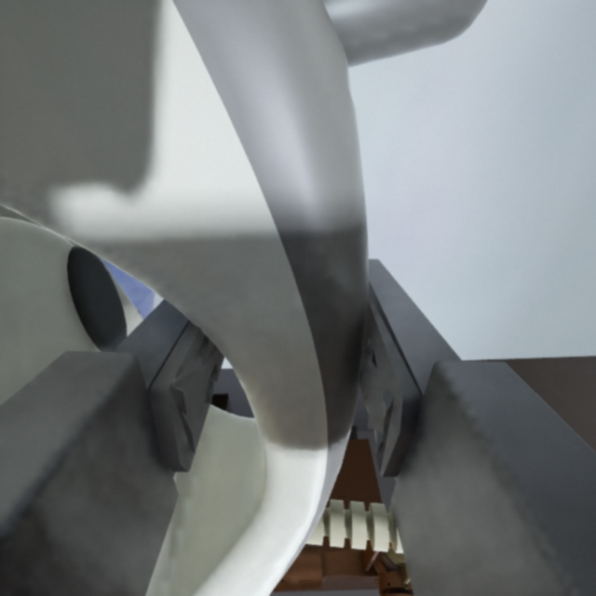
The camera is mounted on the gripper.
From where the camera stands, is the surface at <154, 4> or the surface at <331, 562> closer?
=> surface at <154, 4>
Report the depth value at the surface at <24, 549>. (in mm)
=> 17
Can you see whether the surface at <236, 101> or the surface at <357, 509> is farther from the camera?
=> surface at <357, 509>
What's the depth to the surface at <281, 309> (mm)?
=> 40
